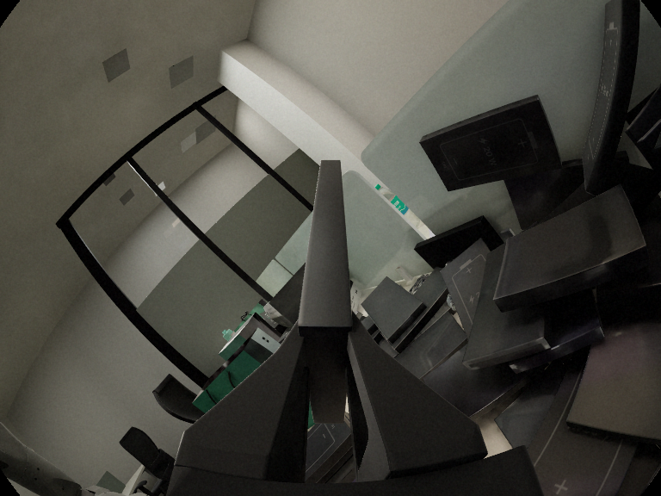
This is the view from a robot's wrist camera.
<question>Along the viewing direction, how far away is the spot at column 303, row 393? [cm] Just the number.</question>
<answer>9.2</answer>
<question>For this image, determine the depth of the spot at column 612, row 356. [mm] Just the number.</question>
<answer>120</answer>
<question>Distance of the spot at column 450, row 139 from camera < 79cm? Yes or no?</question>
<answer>Yes.</answer>
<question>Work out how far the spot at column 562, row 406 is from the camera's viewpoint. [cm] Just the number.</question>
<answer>14.4</answer>
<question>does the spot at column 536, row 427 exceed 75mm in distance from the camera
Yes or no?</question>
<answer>Yes.</answer>
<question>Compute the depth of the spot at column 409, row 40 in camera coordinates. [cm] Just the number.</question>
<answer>141.2</answer>
